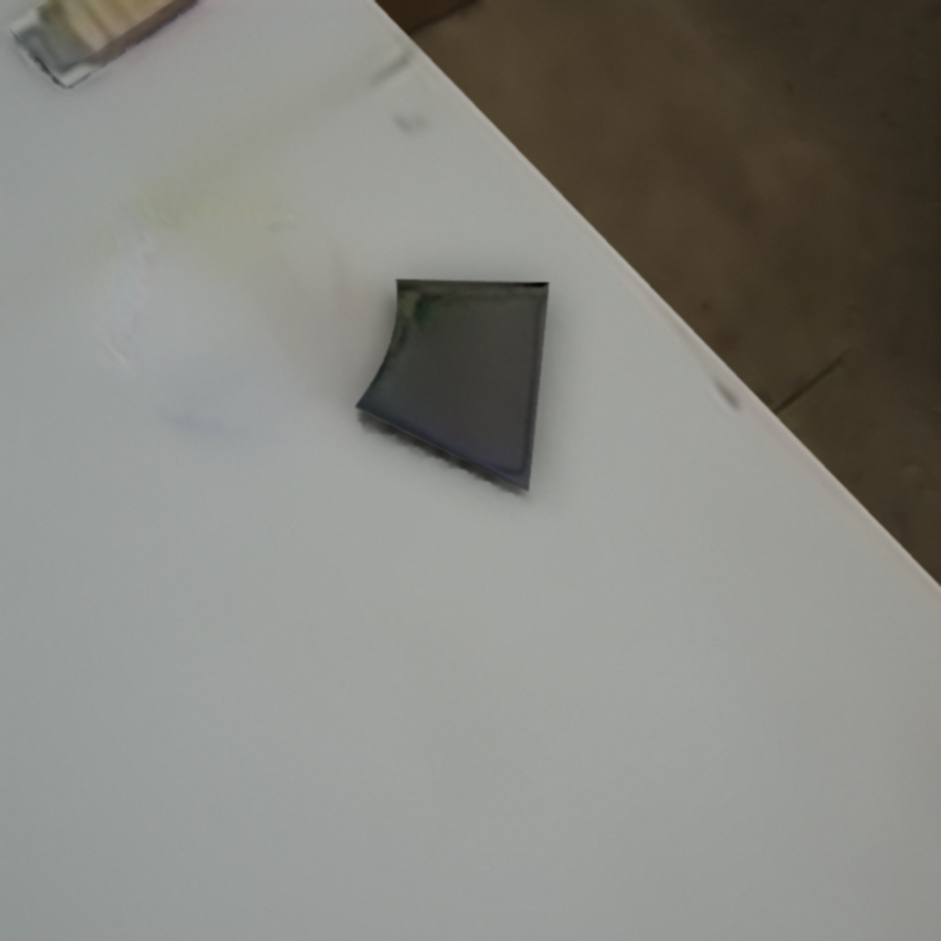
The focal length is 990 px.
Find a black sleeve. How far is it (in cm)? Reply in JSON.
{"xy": [458, 369], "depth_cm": 20.2}
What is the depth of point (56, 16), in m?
0.25
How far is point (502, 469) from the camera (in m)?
0.20
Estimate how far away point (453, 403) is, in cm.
20.1
